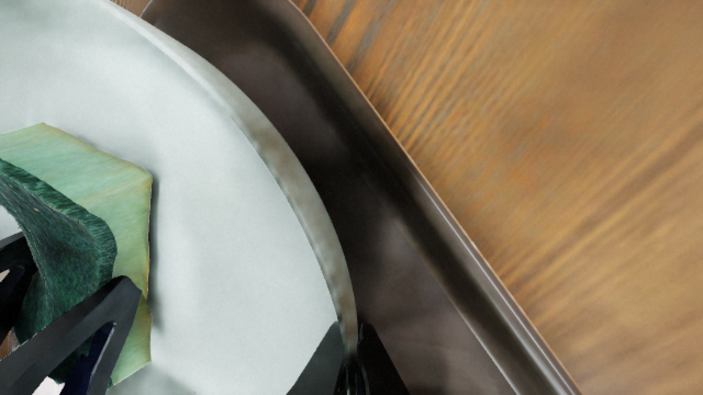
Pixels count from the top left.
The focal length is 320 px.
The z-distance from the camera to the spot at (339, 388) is 6.3 cm.
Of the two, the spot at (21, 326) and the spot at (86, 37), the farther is the spot at (21, 326).
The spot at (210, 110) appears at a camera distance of 9.1 cm.
